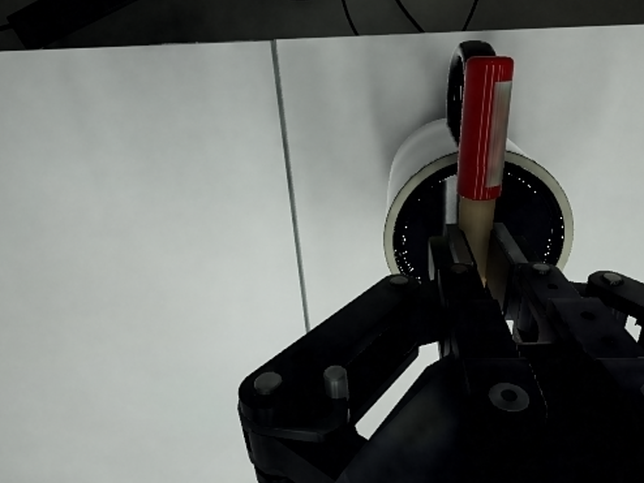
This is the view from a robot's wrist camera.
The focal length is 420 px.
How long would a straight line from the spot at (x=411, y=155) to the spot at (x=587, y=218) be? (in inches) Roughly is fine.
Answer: Around 6 in, point to point.
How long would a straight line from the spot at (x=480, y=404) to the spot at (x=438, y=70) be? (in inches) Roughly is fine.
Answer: Around 9 in, point to point.
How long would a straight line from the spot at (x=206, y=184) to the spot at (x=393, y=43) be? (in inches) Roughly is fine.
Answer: Around 6 in, point to point.
